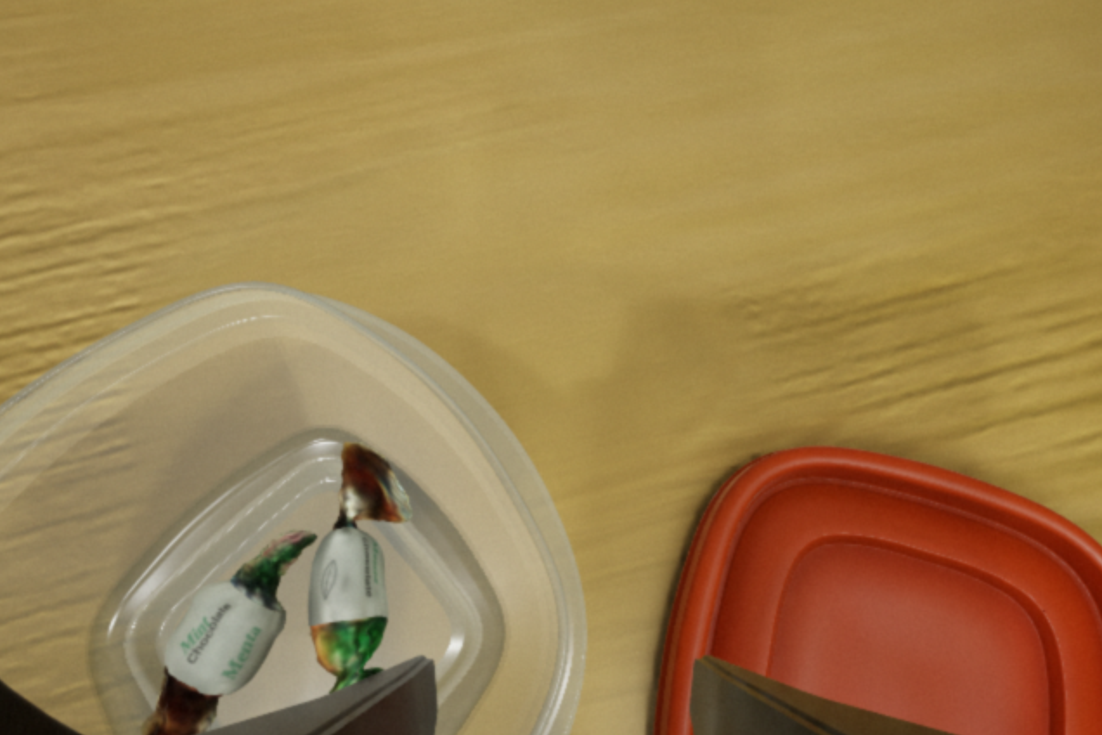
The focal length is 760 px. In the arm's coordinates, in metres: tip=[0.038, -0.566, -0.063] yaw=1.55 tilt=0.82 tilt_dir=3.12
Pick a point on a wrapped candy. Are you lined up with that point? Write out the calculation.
Wrapped candy: at (338, 585)
Spot straight below the gripper: (563, 679)
Offset right in the image ≈ -0.050 m
Offset up in the image ≈ 0.017 m
Image right, in the arm's axes = (cos(yaw), sin(yaw)) = (cos(1.55), sin(1.55)) = (0.021, 1.000)
Image up, in the arm's axes = (-sin(yaw), cos(yaw)) = (-1.000, 0.021)
Move = offset right × image right + offset up × image up = -0.050 × (0.021, 1.000) + 0.017 × (-1.000, 0.021) = (-0.018, -0.050) m
New position = tip + move = (0.038, -0.566) + (-0.018, -0.050) = (0.020, -0.616) m
Length of the move = √((-0.018)² + (-0.050)²) = 0.053 m
Lined up (within 0.02 m)? 0.053 ≥ 0.02, so no
